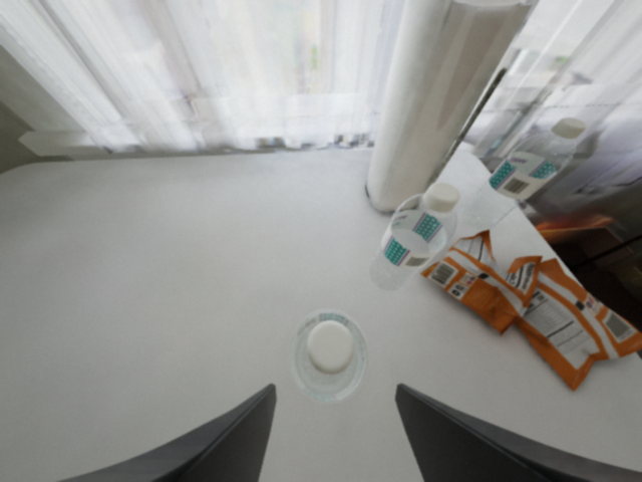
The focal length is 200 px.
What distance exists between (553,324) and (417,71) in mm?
385

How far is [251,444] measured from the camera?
0.069m

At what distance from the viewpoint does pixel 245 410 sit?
6.7 centimetres

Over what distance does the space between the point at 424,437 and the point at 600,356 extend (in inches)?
15.59

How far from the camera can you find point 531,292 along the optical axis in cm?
28.9

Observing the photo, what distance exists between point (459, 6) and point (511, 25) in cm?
6.7

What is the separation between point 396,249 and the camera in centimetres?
23.1

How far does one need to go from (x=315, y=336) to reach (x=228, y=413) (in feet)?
0.191

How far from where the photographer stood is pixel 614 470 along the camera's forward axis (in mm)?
36

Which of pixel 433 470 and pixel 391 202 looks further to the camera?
pixel 391 202

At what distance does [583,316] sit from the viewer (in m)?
0.282

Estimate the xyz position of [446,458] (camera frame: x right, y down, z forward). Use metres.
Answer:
(0.040, 0.069, 0.064)

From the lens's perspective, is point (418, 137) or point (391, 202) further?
point (391, 202)

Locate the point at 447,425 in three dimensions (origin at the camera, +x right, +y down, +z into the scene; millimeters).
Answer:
(40, 58, 63)

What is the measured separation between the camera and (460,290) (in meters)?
0.304

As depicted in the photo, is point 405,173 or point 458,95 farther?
point 405,173

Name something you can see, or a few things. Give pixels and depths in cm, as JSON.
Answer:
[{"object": "thin dark rod", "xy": [487, 94], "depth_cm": 23.7}, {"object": "orange snack bag", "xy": [509, 303], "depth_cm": 29.0}, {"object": "water bottle", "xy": [535, 169], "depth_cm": 27.4}]

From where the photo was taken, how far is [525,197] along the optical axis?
311 mm
